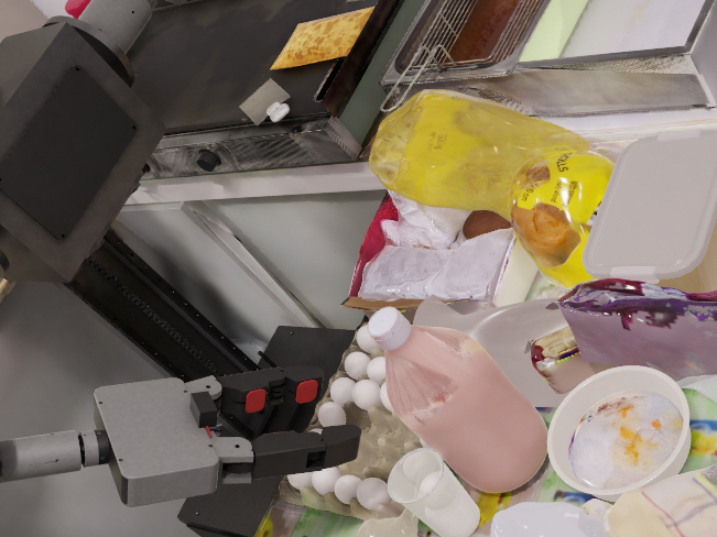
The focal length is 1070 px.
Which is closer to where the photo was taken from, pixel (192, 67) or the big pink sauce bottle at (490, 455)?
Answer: It looks like the big pink sauce bottle at (490, 455) is nearer.
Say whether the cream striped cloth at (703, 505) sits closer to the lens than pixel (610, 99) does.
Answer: yes
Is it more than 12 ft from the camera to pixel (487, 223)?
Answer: no
